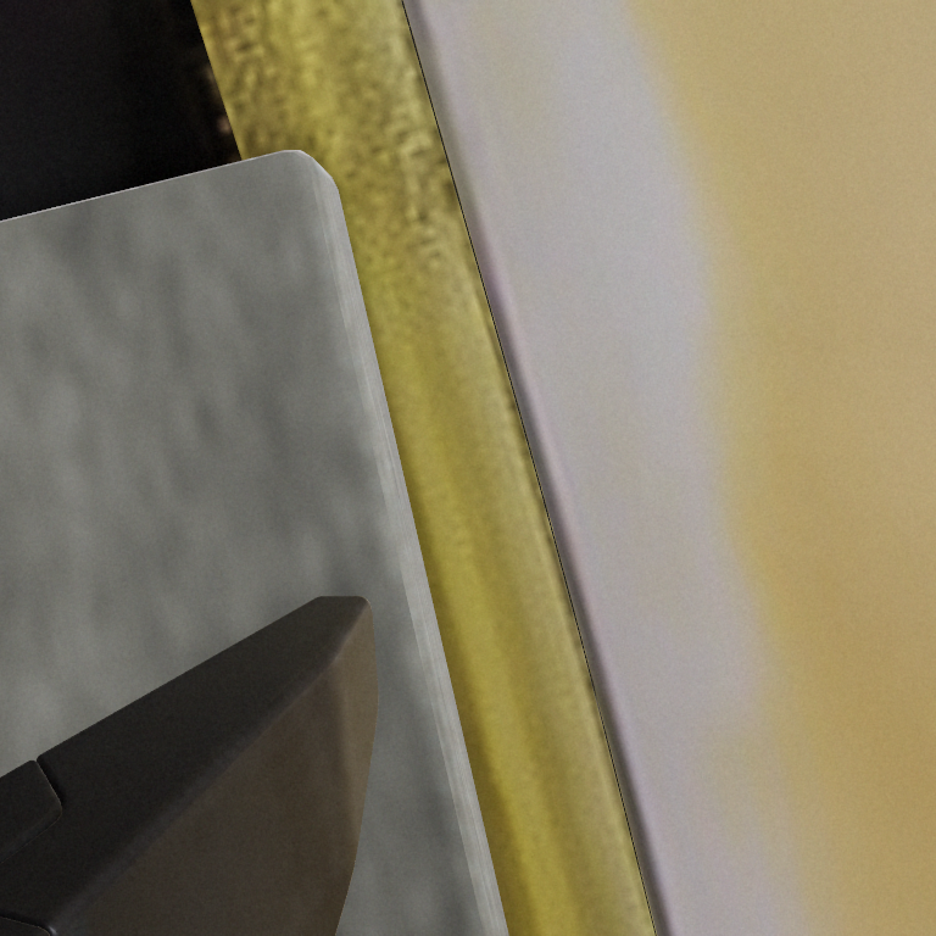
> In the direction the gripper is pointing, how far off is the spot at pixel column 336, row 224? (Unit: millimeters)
55
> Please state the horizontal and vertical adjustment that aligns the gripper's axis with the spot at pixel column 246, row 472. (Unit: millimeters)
left 49; up 0
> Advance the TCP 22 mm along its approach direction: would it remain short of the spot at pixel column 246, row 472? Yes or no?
yes
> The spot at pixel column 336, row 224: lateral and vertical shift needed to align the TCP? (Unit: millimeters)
left 40; up 24
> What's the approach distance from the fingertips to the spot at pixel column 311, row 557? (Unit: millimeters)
36
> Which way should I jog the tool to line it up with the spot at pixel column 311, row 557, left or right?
left
